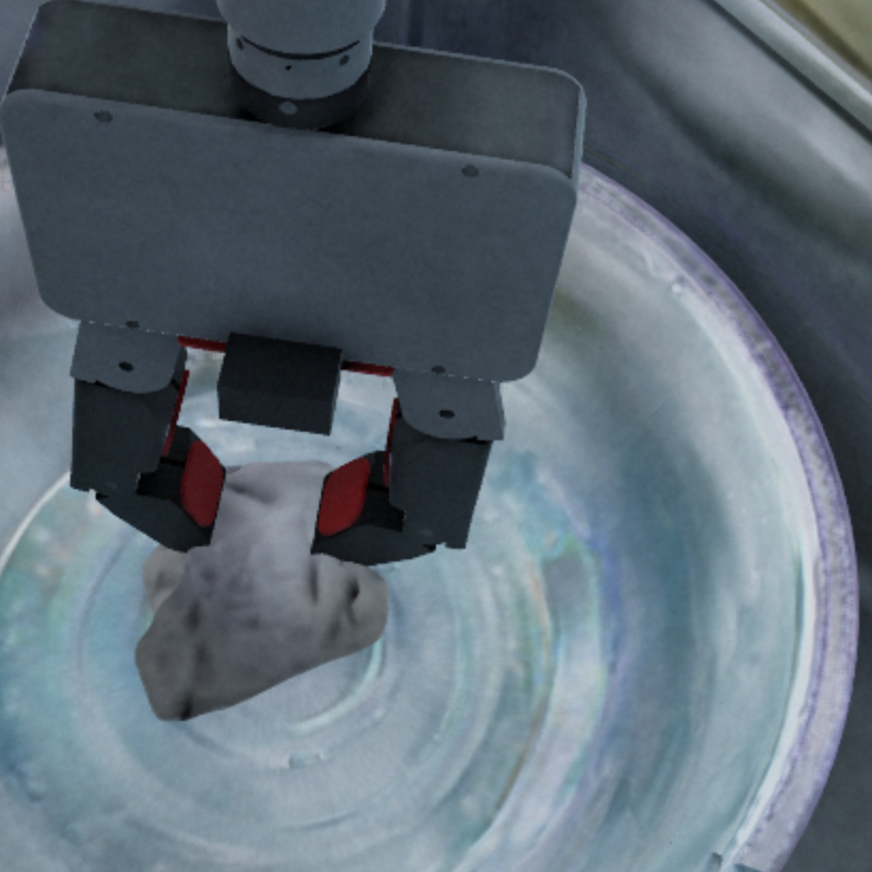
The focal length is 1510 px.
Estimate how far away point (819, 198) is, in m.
0.673
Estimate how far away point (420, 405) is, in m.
0.560
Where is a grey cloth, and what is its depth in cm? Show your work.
Pixel: (275, 537)
Edge pixels: (245, 533), (314, 533)
Apparent span = 314 - 245 = 69 px
Physical span: about 3.1 cm
Distance from the camera = focal length * physical span / apparent span = 1510 * 3.1 / 69 = 67.8 cm
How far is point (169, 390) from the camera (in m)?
0.602
